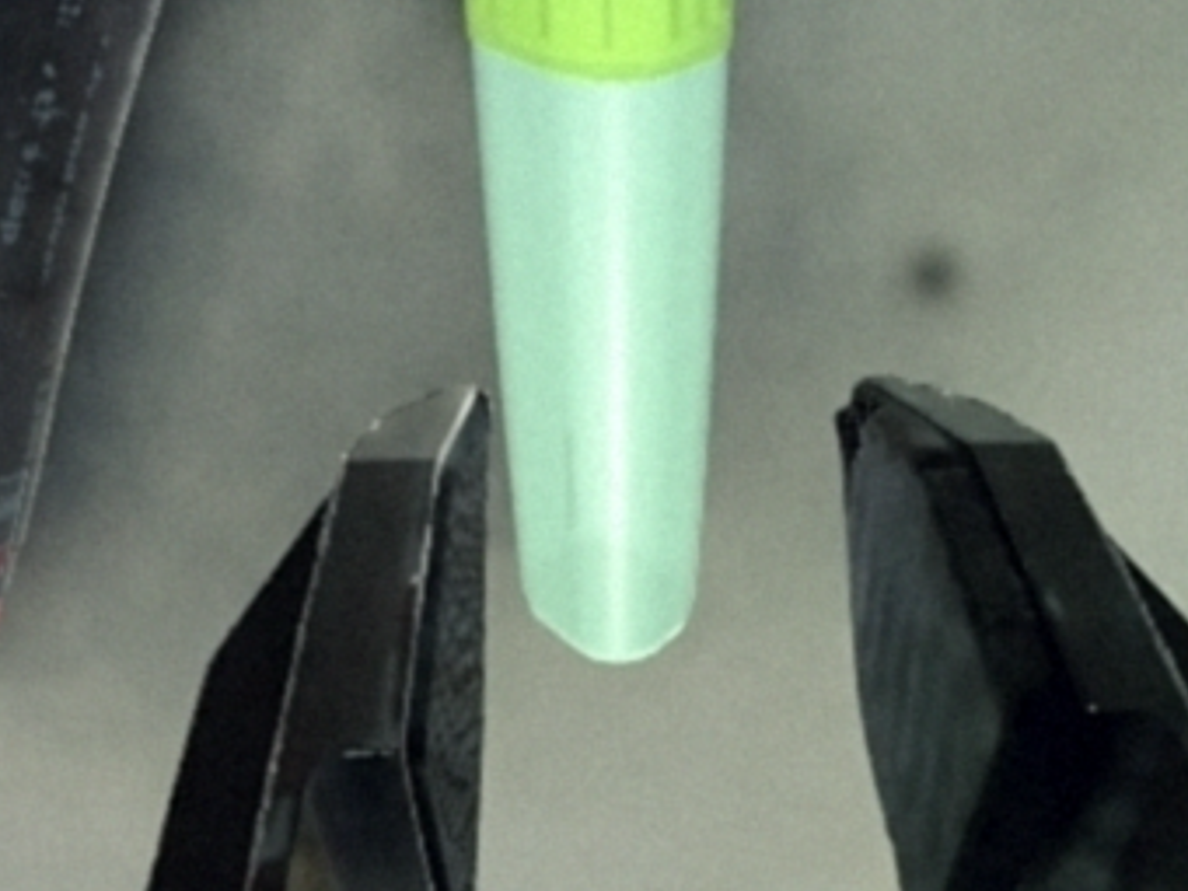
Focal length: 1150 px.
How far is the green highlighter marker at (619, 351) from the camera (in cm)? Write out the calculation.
Physical size ≈ 2.2 cm
Edges: (500, 351), (711, 351)
Size in the image = 711 - 500 = 211 px
Depth = focal length * physical size / size in the image = 1150 * 2.2 / 211 = 12.0 cm
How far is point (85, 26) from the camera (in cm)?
7.4
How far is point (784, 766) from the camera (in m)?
0.23
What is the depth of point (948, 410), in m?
0.09
